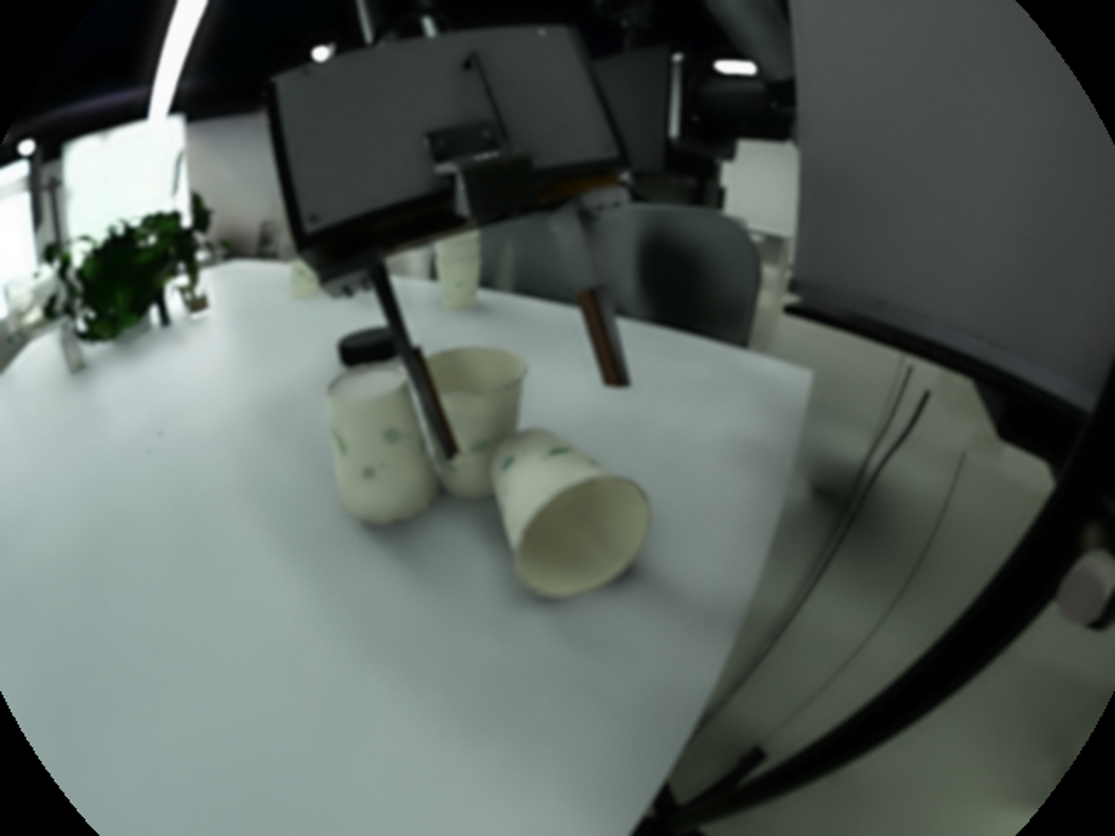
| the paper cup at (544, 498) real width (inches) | 3.5 |
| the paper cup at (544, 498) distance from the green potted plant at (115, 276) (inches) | 35.8 |
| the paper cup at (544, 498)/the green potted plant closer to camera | paper cup |
